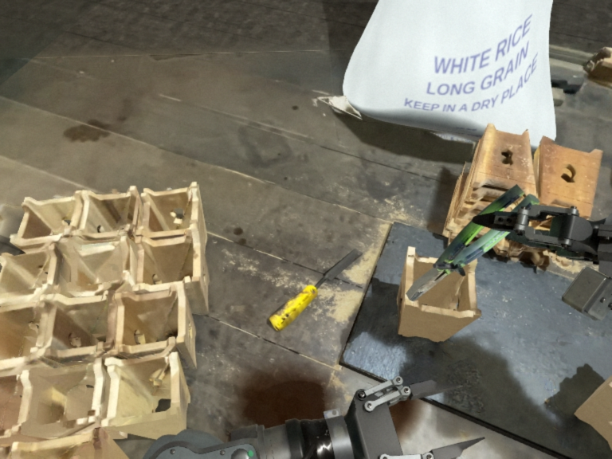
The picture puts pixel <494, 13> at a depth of 82.3cm.
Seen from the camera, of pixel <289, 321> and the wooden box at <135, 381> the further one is pixel <289, 321>.
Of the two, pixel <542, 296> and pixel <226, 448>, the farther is pixel <542, 296>.
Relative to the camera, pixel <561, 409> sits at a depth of 77.1cm.
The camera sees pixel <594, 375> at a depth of 80.2cm.
